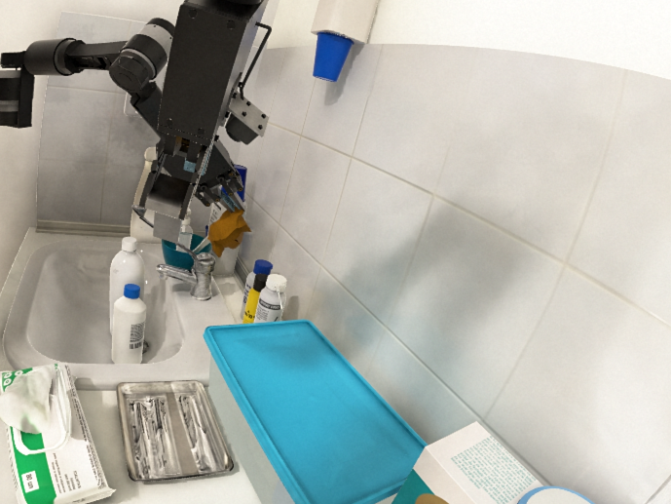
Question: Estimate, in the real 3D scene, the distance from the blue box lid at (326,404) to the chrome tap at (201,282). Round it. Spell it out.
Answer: forty-five centimetres

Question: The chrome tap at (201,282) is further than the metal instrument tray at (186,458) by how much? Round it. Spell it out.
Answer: thirty-four centimetres

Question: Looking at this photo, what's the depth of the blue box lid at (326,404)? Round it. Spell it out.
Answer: forty-eight centimetres

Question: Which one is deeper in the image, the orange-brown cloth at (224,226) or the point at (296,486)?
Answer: the orange-brown cloth at (224,226)

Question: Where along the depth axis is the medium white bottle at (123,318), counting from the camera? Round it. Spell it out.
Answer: sixty-nine centimetres

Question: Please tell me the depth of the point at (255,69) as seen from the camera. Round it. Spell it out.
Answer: one hundred two centimetres

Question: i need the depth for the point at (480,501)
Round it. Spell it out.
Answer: twenty-seven centimetres

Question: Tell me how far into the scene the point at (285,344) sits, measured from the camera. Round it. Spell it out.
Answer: fifty-eight centimetres

